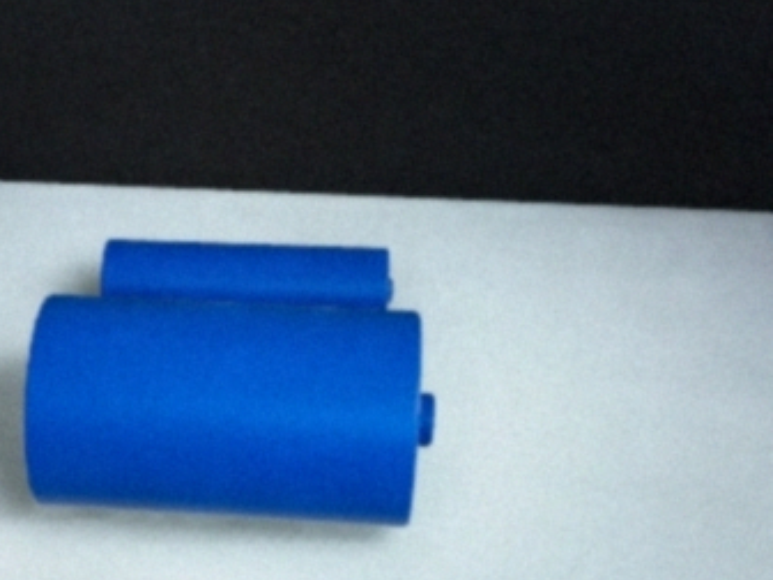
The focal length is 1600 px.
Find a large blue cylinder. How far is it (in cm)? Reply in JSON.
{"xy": [159, 433], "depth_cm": 23.4}
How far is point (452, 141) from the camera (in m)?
0.330
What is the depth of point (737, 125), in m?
0.331
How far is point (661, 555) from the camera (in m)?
0.248
